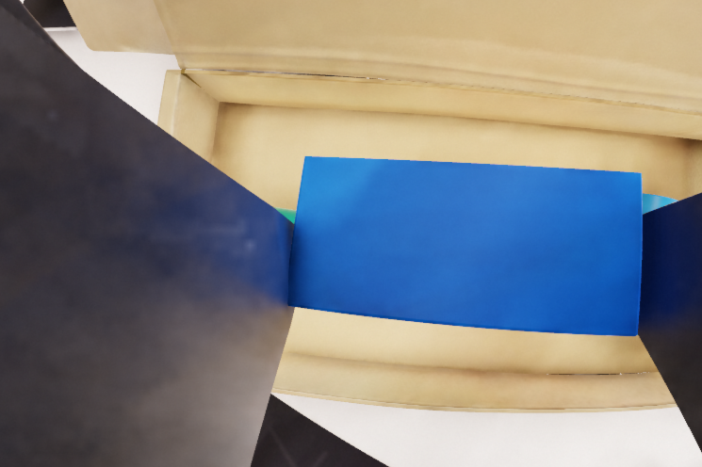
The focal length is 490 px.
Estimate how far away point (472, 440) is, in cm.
21.0
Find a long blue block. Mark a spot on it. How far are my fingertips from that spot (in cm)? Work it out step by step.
Where the fingertips would meet: pixel (455, 248), depth ≈ 9.3 cm
Long blue block: pixel (368, 219), depth ≈ 8.1 cm
Forward = object depth - fingertip depth = 8.1 - 9.3 = -1.2 cm
Right of the fingertips ≈ -1.6 cm
Down from the fingertips ≈ -0.6 cm
Straight-line distance = √(forward² + right² + down²) = √((-1.2)² + (-1.6)² + (-0.6)²) = 2.1 cm
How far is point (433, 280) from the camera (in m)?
0.077
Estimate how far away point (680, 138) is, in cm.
21.2
